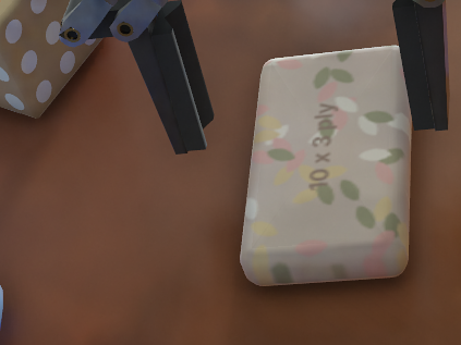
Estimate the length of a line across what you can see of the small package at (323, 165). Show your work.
Physical span ~ 6.1 cm
Endpoints: (250, 164), (410, 167)
Span in pixels = sqrt((410 - 250)**2 + (167 - 164)**2) = 160 px
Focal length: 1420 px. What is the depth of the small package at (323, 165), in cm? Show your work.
Depth = focal length * physical span / span in pixels = 1420 * 6.1 / 160 = 54.1 cm
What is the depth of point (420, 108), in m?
0.511
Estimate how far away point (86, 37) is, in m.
0.505
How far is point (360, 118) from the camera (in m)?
0.547
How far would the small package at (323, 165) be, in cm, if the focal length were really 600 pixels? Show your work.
Depth = focal length * physical span / span in pixels = 600 * 6.1 / 160 = 22.9 cm
